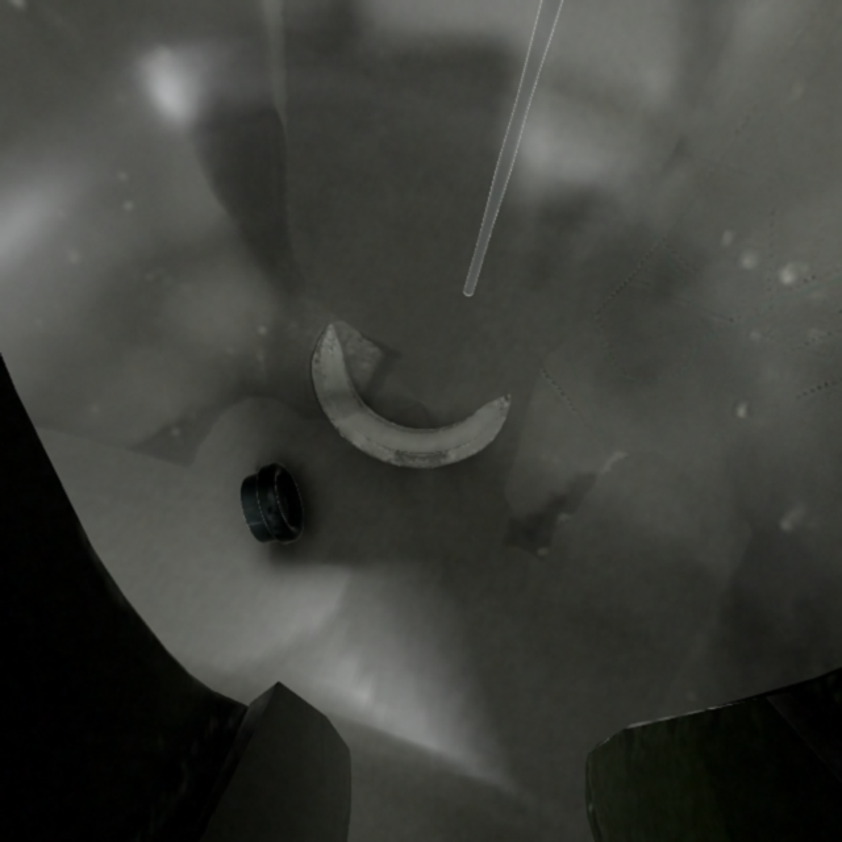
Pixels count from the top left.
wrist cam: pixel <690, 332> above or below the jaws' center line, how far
7.1 centimeters up
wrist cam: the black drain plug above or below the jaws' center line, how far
1.4 centimeters up
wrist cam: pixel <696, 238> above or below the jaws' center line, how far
10.3 centimeters up
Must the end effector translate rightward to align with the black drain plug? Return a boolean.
False
